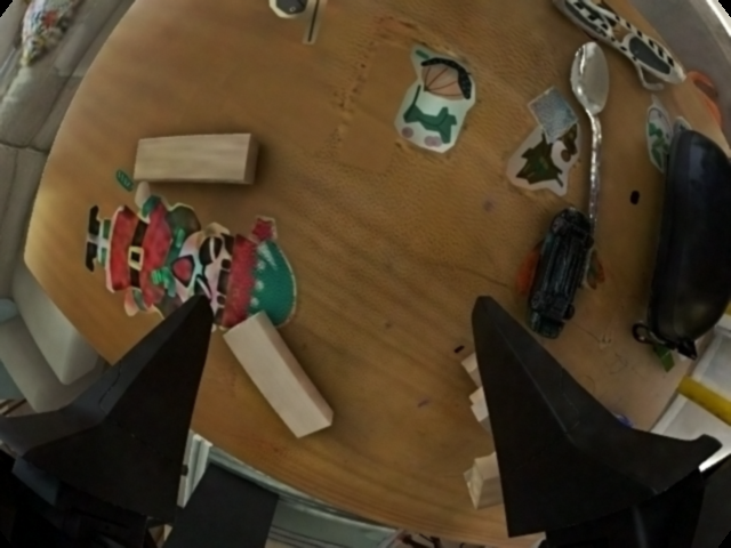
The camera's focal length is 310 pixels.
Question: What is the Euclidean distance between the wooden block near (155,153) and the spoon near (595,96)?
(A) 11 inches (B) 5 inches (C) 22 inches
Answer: (A) 11 inches

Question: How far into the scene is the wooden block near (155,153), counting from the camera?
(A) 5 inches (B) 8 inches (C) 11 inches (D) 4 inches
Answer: (A) 5 inches

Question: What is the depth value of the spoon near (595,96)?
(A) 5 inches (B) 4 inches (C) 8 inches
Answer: (A) 5 inches

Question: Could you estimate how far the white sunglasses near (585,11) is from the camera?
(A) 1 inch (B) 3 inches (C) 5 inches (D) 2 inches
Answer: (C) 5 inches

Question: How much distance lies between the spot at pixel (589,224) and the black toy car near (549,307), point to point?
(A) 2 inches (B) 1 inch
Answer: (A) 2 inches

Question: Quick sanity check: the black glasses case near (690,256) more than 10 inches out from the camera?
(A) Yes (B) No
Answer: (B) No

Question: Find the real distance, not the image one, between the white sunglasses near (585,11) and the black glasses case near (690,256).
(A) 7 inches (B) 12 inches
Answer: (A) 7 inches

